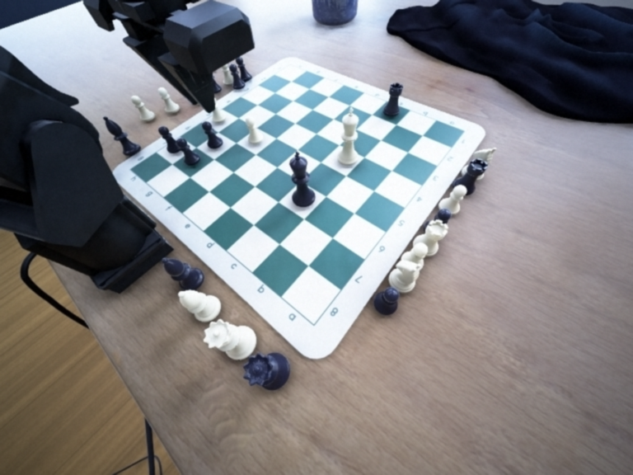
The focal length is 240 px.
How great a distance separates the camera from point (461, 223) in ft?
0.826

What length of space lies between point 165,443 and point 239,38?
0.315 m

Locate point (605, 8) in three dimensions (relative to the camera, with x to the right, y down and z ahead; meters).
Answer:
(0.476, -0.377, 0.402)

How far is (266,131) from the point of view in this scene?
338 millimetres

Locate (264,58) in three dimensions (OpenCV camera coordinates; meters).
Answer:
(-0.094, -0.327, 0.445)

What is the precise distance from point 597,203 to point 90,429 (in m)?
1.350

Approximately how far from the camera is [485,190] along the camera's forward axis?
27.1cm

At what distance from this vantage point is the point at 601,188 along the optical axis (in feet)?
0.864

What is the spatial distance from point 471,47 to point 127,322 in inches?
23.98

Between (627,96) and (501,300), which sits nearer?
(501,300)

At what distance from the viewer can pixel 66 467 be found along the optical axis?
0.759 metres

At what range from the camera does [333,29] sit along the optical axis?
48.8 cm

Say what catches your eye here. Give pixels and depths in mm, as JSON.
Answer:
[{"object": "white chessman", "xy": [215, 336], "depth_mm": 159}]

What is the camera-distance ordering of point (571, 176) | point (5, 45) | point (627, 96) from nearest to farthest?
point (571, 176) < point (627, 96) < point (5, 45)

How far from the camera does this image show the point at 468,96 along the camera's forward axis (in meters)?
0.356

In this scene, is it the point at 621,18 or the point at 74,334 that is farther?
the point at 74,334

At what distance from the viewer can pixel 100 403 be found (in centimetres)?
83.8

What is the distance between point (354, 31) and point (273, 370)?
592 millimetres
